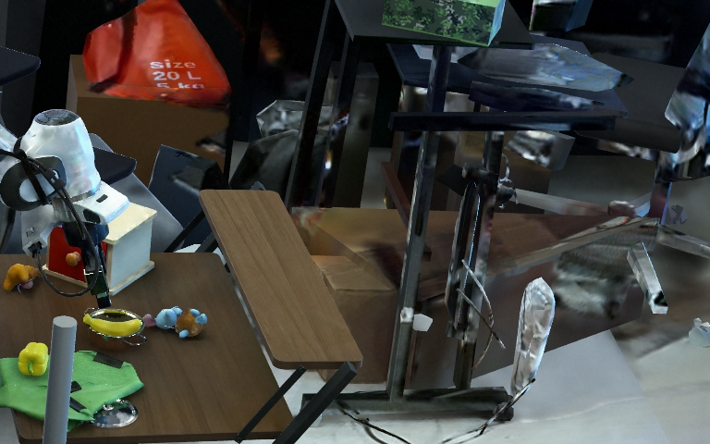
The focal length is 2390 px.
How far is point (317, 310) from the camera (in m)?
3.97
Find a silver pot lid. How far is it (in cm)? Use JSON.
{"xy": [122, 414], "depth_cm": 383.3}
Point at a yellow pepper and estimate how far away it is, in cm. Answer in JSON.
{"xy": [30, 354], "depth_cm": 388.7}
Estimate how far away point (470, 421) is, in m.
5.35
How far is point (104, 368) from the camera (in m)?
3.96
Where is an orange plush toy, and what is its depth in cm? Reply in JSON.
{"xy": [18, 269], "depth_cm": 415.2}
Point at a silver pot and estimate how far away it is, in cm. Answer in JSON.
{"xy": [97, 336], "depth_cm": 401.7}
